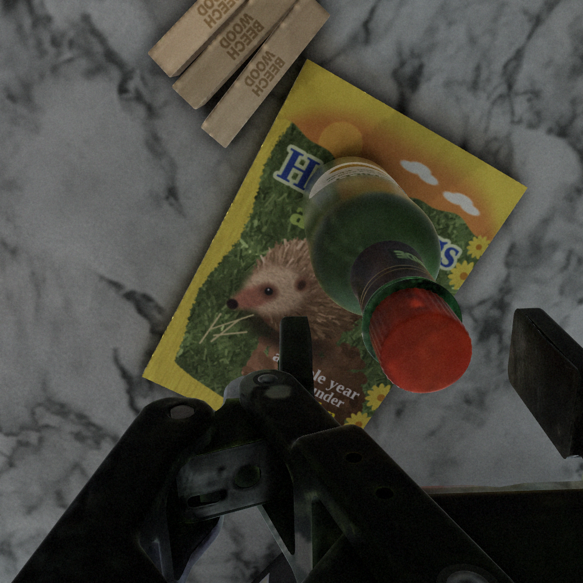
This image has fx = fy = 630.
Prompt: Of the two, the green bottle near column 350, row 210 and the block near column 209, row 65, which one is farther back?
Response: The block.

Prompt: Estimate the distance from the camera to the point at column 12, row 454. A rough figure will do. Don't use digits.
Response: Thirty-eight centimetres.

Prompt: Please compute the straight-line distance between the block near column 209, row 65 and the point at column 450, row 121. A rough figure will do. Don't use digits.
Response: Twelve centimetres.

